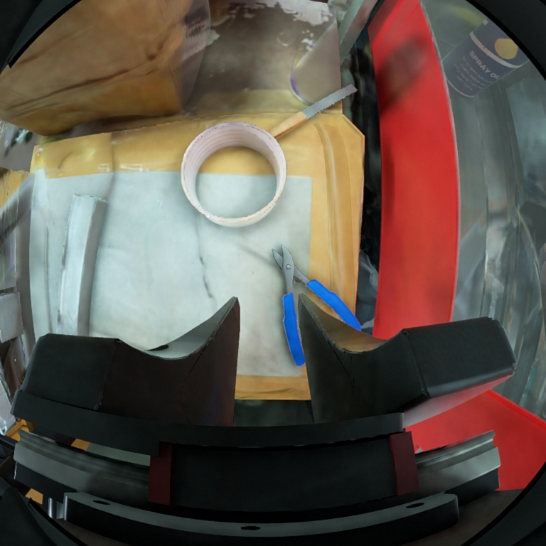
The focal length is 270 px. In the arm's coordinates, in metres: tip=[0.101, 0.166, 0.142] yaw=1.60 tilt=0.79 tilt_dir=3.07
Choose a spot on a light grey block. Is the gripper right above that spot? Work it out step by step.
Light grey block: at (73, 306)
Spot straight below the gripper: (257, 272)
Gap right in the picture ~ -0.192 m
Gap up in the picture ~ -0.021 m
Picture right, in the arm's axes = (cos(yaw), sin(yaw)) = (cos(1.60), sin(1.60)) = (-0.029, 1.000)
Picture up, in the arm's axes = (-sin(yaw), cos(yaw)) = (-1.000, -0.029)
Move = gap right * picture right + gap up * picture up = -0.192 * (-0.029, 1.000) + (-0.021) * (-1.000, -0.029) = (0.027, -0.191) m
Target = tip + move = (0.101, 0.166) + (0.027, -0.191) = (0.128, -0.025) m
Length of the move = sqrt(0.027**2 + (-0.191)**2) = 0.193 m
Lined up (within 0.02 m)? 0.193 >= 0.02, so no
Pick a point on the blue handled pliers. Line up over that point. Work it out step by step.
Blue handled pliers: at (343, 309)
Spot straight below the gripper: (257, 272)
Gap right in the picture ~ 0.083 m
Gap up in the picture ~ -0.041 m
Picture right, in the arm's axes = (cos(yaw), sin(yaw)) = (cos(1.60), sin(1.60)) = (-0.029, 1.000)
Picture up, in the arm's axes = (-sin(yaw), cos(yaw)) = (-1.000, -0.029)
Move = gap right * picture right + gap up * picture up = 0.083 * (-0.029, 1.000) + (-0.041) * (-1.000, -0.029) = (0.039, 0.084) m
Target = tip + move = (0.101, 0.166) + (0.039, 0.084) = (0.140, 0.250) m
Length of the move = sqrt(0.039**2 + 0.084**2) = 0.093 m
Lined up to begin with (within 0.02 m)? 0.093 >= 0.02, so no
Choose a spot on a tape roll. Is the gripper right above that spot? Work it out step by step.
Tape roll: at (227, 134)
Spot straight below the gripper: (257, 272)
Gap right in the picture ~ -0.022 m
Gap up in the picture ~ 0.128 m
Picture right, in the arm's axes = (cos(yaw), sin(yaw)) = (cos(1.60), sin(1.60)) = (-0.029, 1.000)
Picture up, in the arm's axes = (-sin(yaw), cos(yaw)) = (-1.000, -0.029)
Move = gap right * picture right + gap up * picture up = -0.022 * (-0.029, 1.000) + 0.128 * (-1.000, -0.029) = (-0.127, -0.026) m
Target = tip + move = (0.101, 0.166) + (-0.127, -0.026) = (-0.026, 0.140) m
Length of the move = sqrt((-0.127)**2 + (-0.026)**2) = 0.130 m
Lined up (within 0.02 m)? 0.130 >= 0.02, so no
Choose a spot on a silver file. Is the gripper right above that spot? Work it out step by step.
Silver file: at (286, 125)
Spot straight below the gripper: (257, 272)
Gap right in the picture ~ 0.034 m
Gap up in the picture ~ 0.144 m
Picture right, in the arm's axes = (cos(yaw), sin(yaw)) = (cos(1.60), sin(1.60)) = (-0.029, 1.000)
Picture up, in the arm's axes = (-sin(yaw), cos(yaw)) = (-1.000, -0.029)
Move = gap right * picture right + gap up * picture up = 0.034 * (-0.029, 1.000) + 0.144 * (-1.000, -0.029) = (-0.145, 0.030) m
Target = tip + move = (0.101, 0.166) + (-0.145, 0.030) = (-0.044, 0.196) m
Length of the move = sqrt((-0.145)**2 + 0.030**2) = 0.148 m
Lined up (within 0.02 m)? 0.148 >= 0.02, so no
